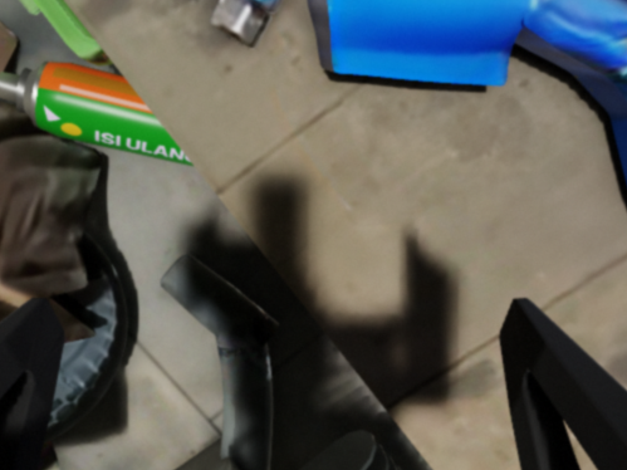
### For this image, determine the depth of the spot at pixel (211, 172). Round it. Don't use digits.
twenty-six centimetres

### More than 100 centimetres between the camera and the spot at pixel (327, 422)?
no

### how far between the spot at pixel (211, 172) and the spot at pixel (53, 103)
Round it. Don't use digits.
eighteen centimetres

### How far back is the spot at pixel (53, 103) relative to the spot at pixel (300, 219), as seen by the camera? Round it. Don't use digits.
eleven centimetres

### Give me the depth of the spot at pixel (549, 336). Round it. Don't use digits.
ten centimetres

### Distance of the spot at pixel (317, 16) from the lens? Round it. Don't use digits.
twenty-three centimetres

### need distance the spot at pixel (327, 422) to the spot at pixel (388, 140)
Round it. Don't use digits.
thirty-four centimetres

